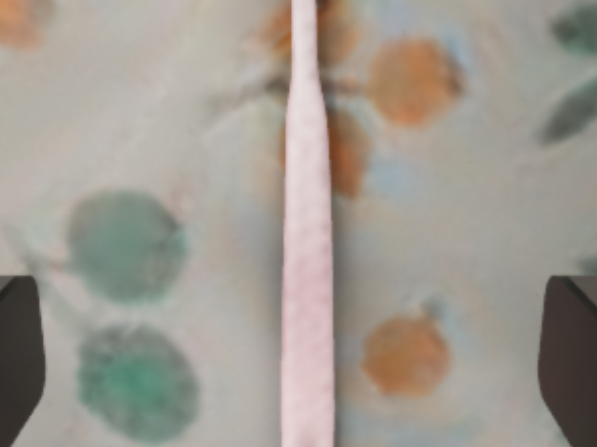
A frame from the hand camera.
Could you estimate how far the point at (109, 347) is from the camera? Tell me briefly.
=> 19.3 centimetres.
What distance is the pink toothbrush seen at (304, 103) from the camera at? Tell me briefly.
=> 16.5 centimetres or so.
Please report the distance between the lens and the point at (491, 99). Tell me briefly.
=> About 17.3 centimetres.
